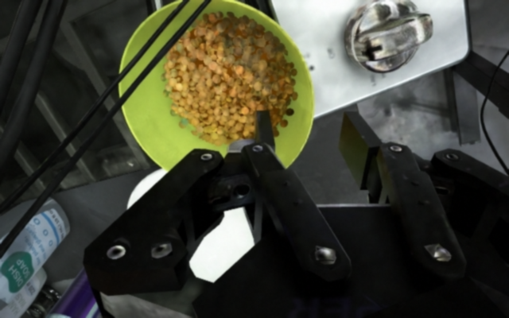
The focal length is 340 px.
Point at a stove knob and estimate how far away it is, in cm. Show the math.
Location: (394, 24)
Edges: (344, 36), (430, 36)
Apparent size = 430 − 344 = 86 px
True size ≈ 5.5 cm
Depth = focal length × true size / apparent size = 340 × 5.5 / 86 = 21.7 cm
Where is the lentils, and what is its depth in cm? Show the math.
Location: (233, 42)
Edges: (235, 66), (254, 20)
Apparent size = √((254 − 235)² + (66 − 20)²) = 50 px
True size ≈ 3.1 cm
Depth = focal length × true size / apparent size = 340 × 3.1 / 50 = 21.1 cm
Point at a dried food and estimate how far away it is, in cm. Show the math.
Location: (231, 84)
Edges: (201, 75), (248, 101)
Apparent size = √((248 − 201)² + (101 − 75)²) = 54 px
True size ≈ 3.8 cm
Depth = focal length × true size / apparent size = 340 × 3.8 / 54 = 23.9 cm
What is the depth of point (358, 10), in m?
0.23
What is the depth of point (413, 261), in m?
0.08
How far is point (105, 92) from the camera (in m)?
0.09
